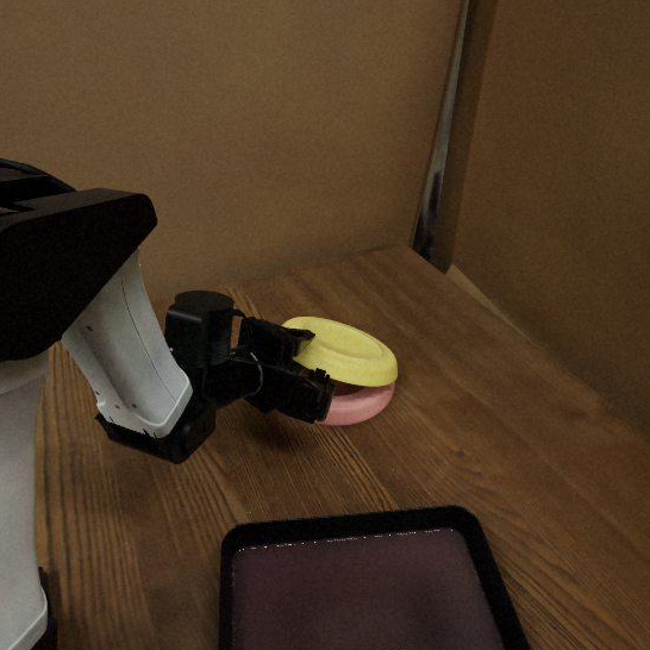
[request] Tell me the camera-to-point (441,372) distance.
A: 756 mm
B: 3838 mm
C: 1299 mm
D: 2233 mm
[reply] A
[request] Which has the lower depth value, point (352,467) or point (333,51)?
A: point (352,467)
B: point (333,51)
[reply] A
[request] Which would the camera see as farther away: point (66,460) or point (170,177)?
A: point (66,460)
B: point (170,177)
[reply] B
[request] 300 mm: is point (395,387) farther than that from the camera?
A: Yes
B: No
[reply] A
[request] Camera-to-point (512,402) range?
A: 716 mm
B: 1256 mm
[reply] A
